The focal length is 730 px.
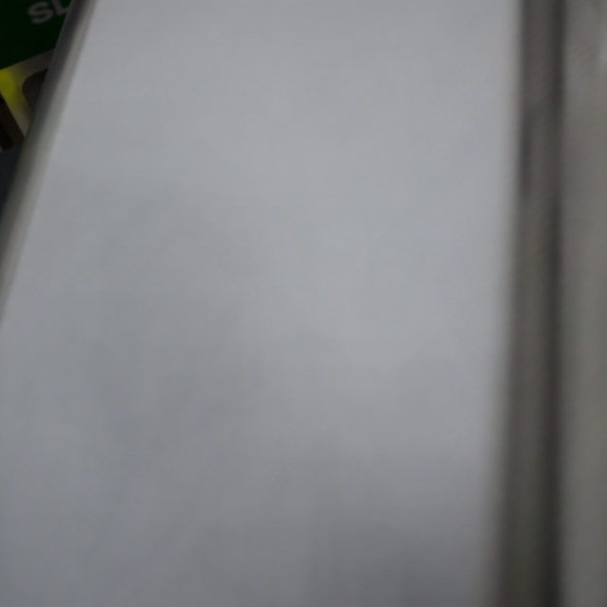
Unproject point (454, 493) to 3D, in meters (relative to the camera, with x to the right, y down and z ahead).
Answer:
(0.018, 0.023, 0.088)

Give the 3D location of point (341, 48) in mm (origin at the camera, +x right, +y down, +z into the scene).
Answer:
(6, -41, 116)

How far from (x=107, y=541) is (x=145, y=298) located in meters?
0.03

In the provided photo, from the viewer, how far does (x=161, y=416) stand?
0.299 ft

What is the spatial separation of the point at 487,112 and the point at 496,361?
0.04m

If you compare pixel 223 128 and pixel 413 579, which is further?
pixel 223 128

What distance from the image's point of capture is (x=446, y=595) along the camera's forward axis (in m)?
0.08

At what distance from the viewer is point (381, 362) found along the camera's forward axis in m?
0.10

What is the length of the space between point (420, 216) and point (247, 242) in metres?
0.03

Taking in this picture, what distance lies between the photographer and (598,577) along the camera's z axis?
0.275ft

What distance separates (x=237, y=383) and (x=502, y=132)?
0.06 m

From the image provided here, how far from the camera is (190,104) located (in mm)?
110

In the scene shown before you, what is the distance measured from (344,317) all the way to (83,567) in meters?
0.04

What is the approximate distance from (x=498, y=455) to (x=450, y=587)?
0.02m

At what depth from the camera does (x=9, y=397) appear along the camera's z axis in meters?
0.09

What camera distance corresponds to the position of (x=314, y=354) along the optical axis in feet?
0.31

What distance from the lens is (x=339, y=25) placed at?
4.65 inches

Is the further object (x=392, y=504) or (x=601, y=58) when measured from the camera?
(x=601, y=58)

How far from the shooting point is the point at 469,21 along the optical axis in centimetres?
11.9

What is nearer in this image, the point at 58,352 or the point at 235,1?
the point at 58,352

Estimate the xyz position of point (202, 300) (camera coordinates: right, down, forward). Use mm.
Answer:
(-13, 0, 98)
